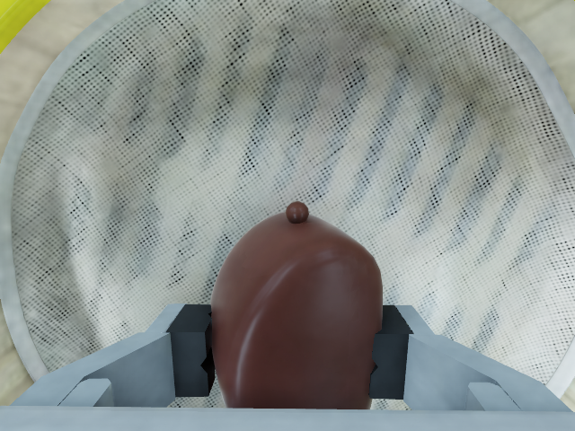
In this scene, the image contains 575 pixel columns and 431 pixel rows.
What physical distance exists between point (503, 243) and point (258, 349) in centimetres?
10.6

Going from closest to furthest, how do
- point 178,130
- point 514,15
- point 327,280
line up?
point 327,280, point 514,15, point 178,130

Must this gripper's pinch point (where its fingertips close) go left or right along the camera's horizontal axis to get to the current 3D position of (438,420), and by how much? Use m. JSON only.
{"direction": "right", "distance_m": 0.018}

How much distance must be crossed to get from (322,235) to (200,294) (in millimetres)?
74

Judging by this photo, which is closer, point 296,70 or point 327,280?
point 327,280

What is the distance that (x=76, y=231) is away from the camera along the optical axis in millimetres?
119

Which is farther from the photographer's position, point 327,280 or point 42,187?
point 42,187

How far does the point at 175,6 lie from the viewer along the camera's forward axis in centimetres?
9.5

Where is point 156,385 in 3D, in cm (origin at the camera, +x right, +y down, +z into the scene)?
(-3.0, 3.9, 7.1)

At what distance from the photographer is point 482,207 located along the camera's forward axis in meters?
0.12

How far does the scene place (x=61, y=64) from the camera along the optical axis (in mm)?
91

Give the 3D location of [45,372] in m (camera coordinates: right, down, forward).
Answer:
(-0.093, 0.060, 0.119)

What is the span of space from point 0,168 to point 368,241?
12.5 centimetres

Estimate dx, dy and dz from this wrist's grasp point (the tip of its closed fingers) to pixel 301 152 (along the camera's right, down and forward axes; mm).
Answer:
(4, -55, 18)

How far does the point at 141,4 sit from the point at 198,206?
0.06 metres

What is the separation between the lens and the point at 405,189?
4.51 inches

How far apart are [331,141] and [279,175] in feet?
0.07

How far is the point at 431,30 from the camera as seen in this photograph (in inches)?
3.97

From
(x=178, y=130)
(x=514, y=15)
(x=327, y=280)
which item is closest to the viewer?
(x=327, y=280)

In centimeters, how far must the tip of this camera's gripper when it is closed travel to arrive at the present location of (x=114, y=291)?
7.6

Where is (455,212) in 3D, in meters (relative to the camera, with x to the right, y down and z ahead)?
(0.063, -0.001, 0.117)

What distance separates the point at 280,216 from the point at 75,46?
3.01 inches

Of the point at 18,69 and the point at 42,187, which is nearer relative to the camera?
the point at 18,69

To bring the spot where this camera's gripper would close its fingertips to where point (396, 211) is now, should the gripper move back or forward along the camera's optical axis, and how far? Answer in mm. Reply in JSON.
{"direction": "forward", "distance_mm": 23}

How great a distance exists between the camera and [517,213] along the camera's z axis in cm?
11.7

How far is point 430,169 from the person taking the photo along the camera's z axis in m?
0.11

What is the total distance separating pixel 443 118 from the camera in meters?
0.11
